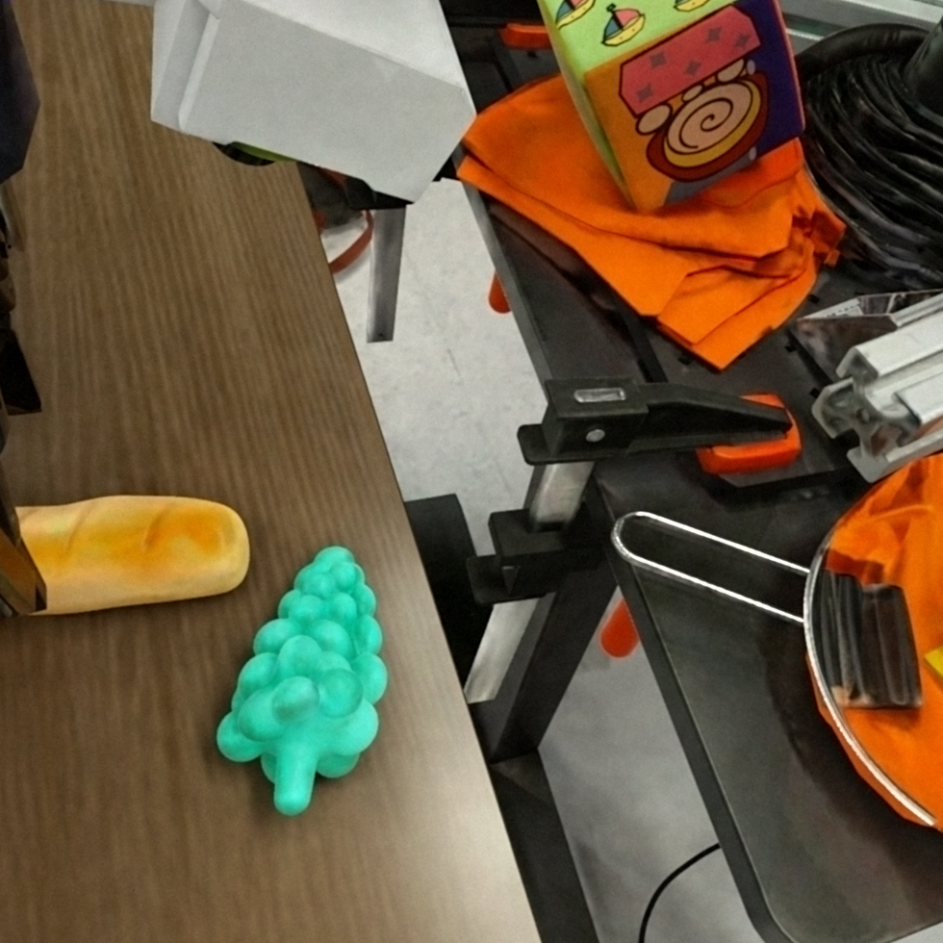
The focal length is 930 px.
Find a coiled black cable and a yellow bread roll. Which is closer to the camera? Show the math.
Coiled black cable: at (832, 155), depth ≈ 42.4 cm
Yellow bread roll: at (154, 543), depth ≈ 27.4 cm
Compare the depths: 27.4 < 42.4
Closer to the camera: yellow bread roll
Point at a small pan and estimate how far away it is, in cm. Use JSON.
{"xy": [811, 616], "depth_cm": 30.7}
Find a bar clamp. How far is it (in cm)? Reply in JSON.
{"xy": [713, 425], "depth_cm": 33.8}
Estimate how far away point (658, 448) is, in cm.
33.3
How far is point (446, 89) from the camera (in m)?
0.13
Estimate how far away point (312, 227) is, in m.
0.39
